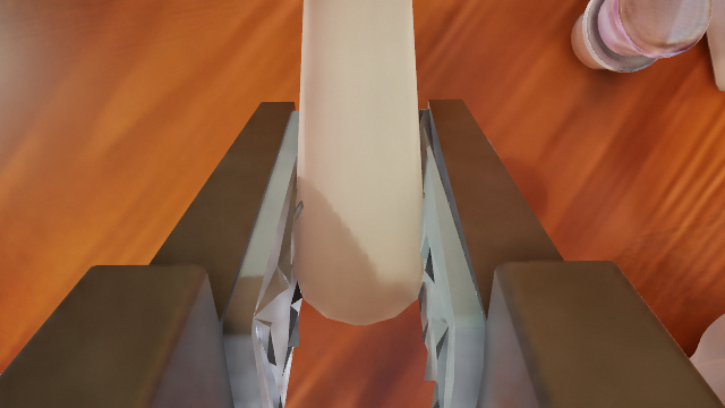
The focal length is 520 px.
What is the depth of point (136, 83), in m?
0.236
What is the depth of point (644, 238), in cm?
26.8
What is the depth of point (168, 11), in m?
0.236
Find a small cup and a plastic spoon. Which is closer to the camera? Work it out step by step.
Small cup: at (593, 53), depth ≈ 23.5 cm
Plastic spoon: at (347, 64), depth ≈ 6.0 cm
Depths: 6.0 < 23.5
Closer to the camera: plastic spoon
